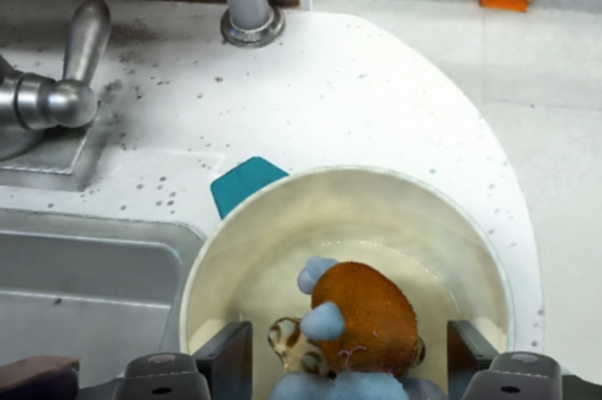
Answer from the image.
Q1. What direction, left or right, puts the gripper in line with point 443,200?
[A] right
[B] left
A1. [A] right

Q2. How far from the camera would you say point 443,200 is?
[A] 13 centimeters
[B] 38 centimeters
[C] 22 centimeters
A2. [C] 22 centimeters

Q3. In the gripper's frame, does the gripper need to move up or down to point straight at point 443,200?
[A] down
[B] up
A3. [B] up

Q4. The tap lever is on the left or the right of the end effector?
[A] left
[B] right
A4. [A] left

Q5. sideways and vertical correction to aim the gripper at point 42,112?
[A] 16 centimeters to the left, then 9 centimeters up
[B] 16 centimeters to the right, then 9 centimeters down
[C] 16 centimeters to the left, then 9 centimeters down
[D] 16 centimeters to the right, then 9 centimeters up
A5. [A] 16 centimeters to the left, then 9 centimeters up

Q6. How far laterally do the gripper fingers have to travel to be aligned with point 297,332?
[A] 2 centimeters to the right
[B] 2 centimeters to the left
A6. [B] 2 centimeters to the left

